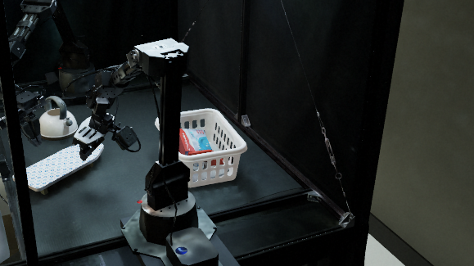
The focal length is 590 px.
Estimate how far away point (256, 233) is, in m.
1.416
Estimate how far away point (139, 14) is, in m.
2.252
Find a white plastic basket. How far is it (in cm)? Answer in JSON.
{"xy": [210, 114], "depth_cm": 177.4}
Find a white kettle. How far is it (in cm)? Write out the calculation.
Position in the image: (51, 123)
Opposite edges: (58, 97), (58, 140)
Apparent size = 140 − 97 = 43 px
True size ≈ 13.4 cm
Depth = focal length × true size ÷ apparent size = 590 × 13.4 ÷ 43 = 183.9 cm
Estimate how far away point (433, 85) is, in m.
2.159
